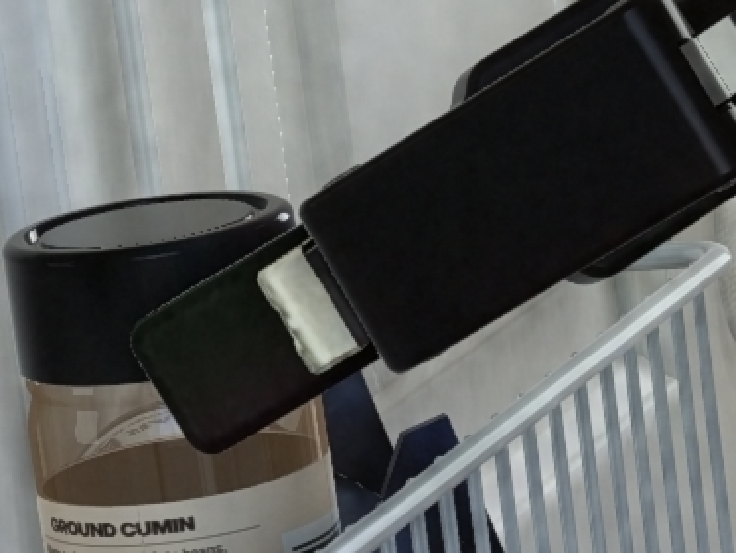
The distance from the camera to point 545,338 minus the distance to point 83,253 comes out to 451 mm.
In terms of distance to the camera, between point 145,117 and point 549,93 the larger belongs to point 145,117.
The camera is separated from point 162,89 by 1043 mm.
From where the picture was taken, point 375,415 is about 962 mm away.
Straight-line distance, point 375,415 to point 162,89: 108 mm.
Point 265,182 lies at roughly 1088 mm from the camera.
